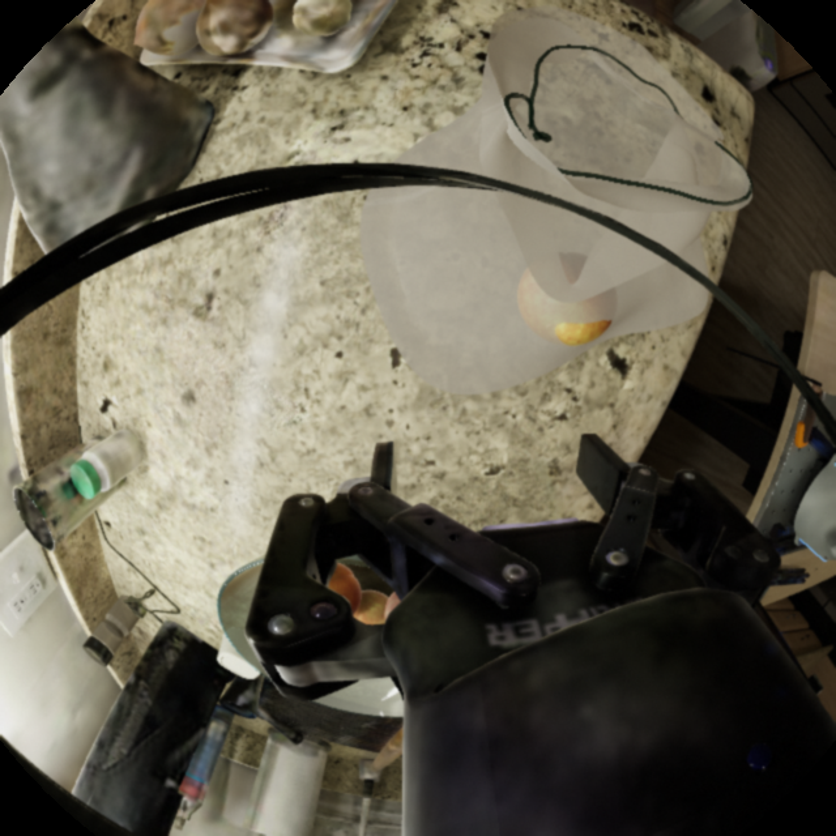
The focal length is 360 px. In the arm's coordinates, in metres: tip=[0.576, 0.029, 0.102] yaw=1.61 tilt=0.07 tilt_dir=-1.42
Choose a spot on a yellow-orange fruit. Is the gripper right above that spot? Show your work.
Yellow-orange fruit: at (575, 336)
Spot straight below the gripper: (469, 391)
Error right in the picture ≈ 0.069 m
Error up in the picture ≈ 0.044 m
Picture right, in the arm's axes = (cos(yaw), sin(yaw)) = (cos(1.61), sin(1.61)) = (-0.039, 0.999)
Picture up, in the arm's axes = (-sin(yaw), cos(yaw)) = (-0.999, -0.039)
Move = error right × picture right + error up × picture up = 0.069 × (-0.039, 0.999) + 0.044 × (-0.999, -0.039) = (-0.047, 0.067) m
Target = tip + move = (0.576, 0.029) + (-0.047, 0.067) = (0.529, 0.096) m
Length of the move = √((-0.047)² + 0.067²) = 0.082 m
Lined up (within 0.02 m)? 0.082 ≥ 0.02, so no
